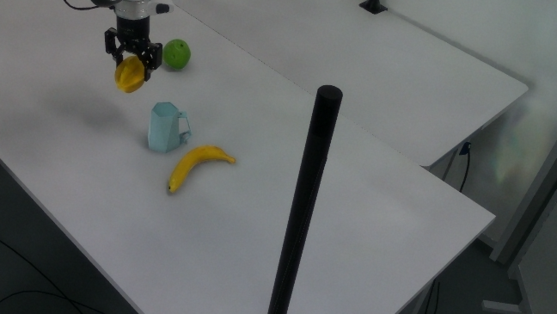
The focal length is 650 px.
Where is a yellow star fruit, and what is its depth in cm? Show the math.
Pixel: (134, 69)
Endpoints: (115, 73), (144, 73)
Size in the image = 144 - 115 = 29 px
Actual size ~ 6.9 cm
Depth = focal length * actual size / size in the image = 650 * 6.9 / 29 = 154.7 cm
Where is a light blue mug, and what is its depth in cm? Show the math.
Pixel: (160, 134)
Endpoints: (169, 102), (169, 151)
Size in the image = 151 - 102 = 49 px
Actual size ~ 12.1 cm
Depth = focal length * actual size / size in the image = 650 * 12.1 / 49 = 160.5 cm
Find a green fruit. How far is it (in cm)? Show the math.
Pixel: (179, 57)
Endpoints: (166, 43), (187, 64)
Size in the image = sqrt((187 - 166)**2 + (64 - 43)**2) = 30 px
Actual size ~ 8.2 cm
Depth = focal length * actual size / size in the image = 650 * 8.2 / 30 = 177.7 cm
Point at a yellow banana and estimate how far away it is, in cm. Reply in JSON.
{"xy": [204, 151], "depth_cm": 158.1}
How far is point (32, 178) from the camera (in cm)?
150.1
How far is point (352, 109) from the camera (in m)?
1.82
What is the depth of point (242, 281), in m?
1.34
